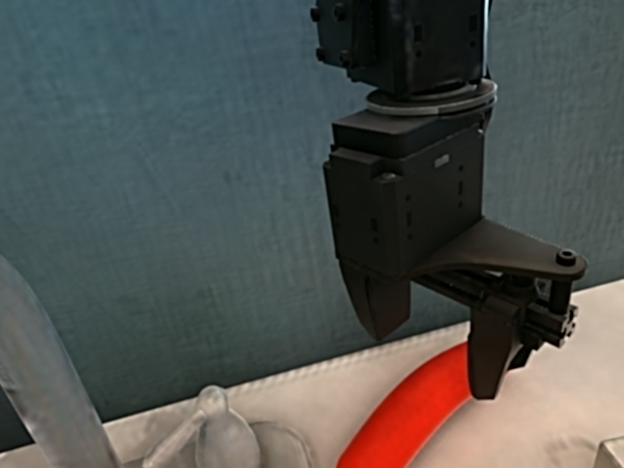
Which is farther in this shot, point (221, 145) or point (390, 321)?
point (221, 145)

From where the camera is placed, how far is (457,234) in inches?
5.60

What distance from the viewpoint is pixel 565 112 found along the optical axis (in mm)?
252

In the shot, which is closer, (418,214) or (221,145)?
(418,214)

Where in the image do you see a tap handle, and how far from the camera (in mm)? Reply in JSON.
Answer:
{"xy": [236, 461], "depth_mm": 180}

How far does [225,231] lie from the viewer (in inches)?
9.47

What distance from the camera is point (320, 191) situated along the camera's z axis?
0.794 ft

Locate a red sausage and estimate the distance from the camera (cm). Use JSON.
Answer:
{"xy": [445, 381], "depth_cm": 20.0}

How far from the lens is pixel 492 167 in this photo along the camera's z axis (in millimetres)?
258

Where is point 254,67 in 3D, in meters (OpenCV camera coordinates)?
(-0.026, -0.076, 0.207)

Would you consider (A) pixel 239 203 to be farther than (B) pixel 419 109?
Yes

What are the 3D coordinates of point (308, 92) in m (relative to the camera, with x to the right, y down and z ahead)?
(-0.002, -0.068, 0.217)

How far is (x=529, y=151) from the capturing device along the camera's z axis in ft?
0.847

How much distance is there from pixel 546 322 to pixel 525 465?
3.63 inches

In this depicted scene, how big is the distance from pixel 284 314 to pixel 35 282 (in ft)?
0.431

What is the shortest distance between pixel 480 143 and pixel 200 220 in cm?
14.8

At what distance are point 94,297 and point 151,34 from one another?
136 mm

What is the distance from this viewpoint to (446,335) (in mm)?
259

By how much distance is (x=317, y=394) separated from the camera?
23.5 cm
